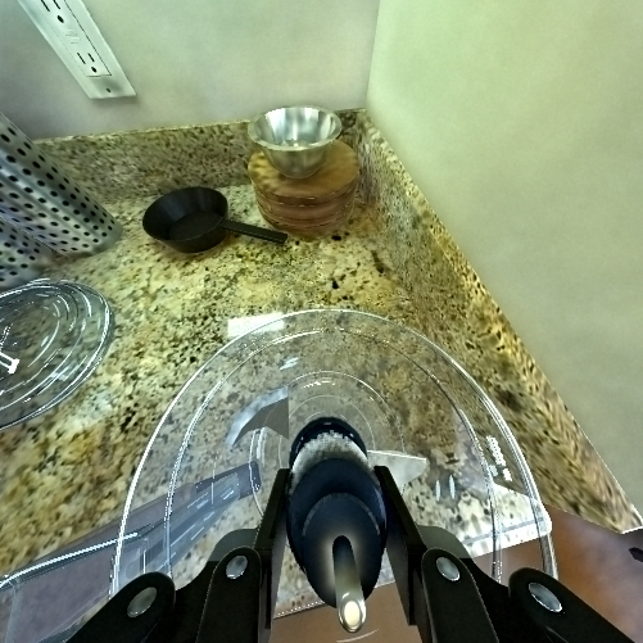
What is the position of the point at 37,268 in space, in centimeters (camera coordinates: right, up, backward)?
(-48.3, 9.1, -33.8)

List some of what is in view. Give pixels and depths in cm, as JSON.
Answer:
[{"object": "small steel bowl", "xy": [313, 130], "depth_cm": 32.2}, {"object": "steel utensil holder", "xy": [42, 198], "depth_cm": 27.9}, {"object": "blue food processor blade", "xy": [327, 467], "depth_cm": 7.1}, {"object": "round wooden board", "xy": [295, 217], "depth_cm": 33.3}, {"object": "small black skillet", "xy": [173, 225], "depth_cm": 38.4}]

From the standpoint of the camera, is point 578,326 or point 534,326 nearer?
point 578,326

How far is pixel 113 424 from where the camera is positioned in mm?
244

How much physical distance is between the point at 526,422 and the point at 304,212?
1.198 feet

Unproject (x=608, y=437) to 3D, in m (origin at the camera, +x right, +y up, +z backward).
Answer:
(0.194, -0.077, -0.135)

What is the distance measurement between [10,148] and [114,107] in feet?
0.519

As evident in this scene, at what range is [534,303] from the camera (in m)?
0.162

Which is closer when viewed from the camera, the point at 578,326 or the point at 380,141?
the point at 578,326

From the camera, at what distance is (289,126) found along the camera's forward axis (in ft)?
1.055

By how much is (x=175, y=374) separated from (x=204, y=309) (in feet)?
0.326

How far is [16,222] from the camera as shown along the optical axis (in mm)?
288

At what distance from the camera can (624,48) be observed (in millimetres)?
100

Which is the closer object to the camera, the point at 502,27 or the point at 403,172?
the point at 502,27

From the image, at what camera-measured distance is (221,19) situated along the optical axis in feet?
0.872

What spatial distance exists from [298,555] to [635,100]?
0.253m

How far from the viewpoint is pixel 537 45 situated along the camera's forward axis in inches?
5.14

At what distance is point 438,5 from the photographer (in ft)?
0.632
